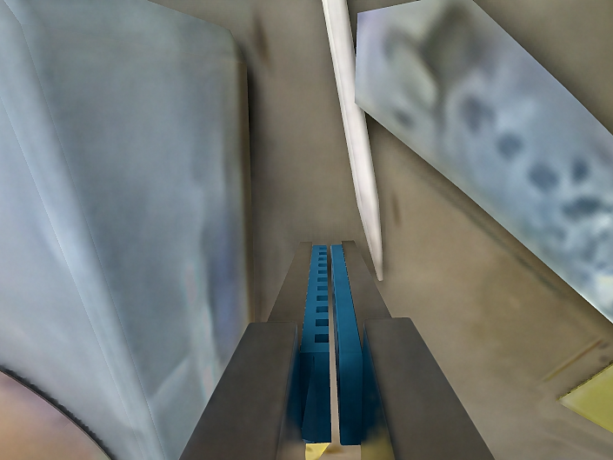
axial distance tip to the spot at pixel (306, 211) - 0.005 m.
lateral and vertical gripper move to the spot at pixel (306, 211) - 0.006 m to the left, 0.016 m up.
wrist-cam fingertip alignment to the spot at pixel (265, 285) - 0.021 m to the left, 0.011 m down.
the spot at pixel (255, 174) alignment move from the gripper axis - 0.020 m to the left, 0.026 m up.
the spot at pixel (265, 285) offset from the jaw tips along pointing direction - 0.013 m.
